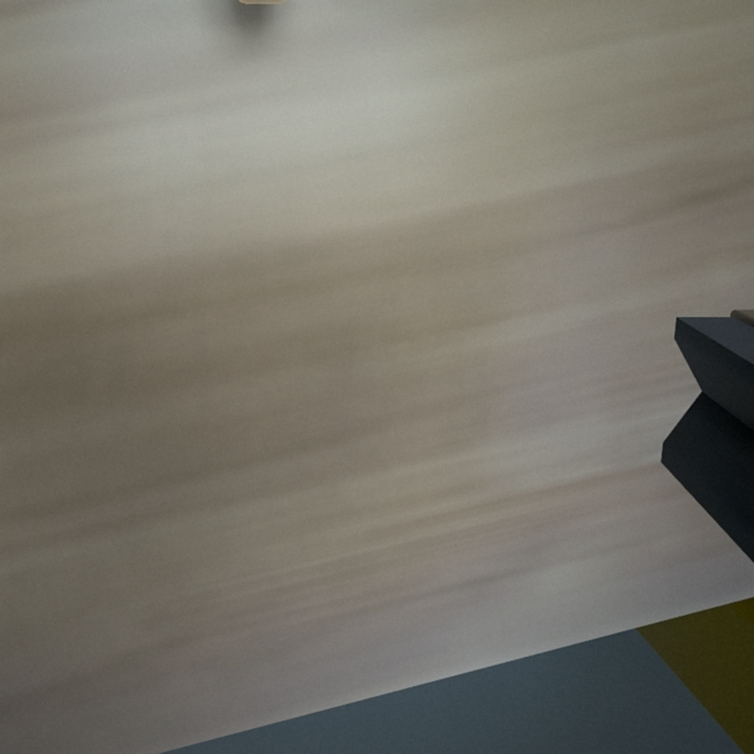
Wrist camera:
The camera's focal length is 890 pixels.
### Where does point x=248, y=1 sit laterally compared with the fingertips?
Left: 19mm

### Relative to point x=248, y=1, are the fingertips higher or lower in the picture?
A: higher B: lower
B

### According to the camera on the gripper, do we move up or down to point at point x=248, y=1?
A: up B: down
A

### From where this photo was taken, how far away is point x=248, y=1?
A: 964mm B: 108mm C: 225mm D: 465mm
C

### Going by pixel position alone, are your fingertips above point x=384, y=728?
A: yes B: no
A

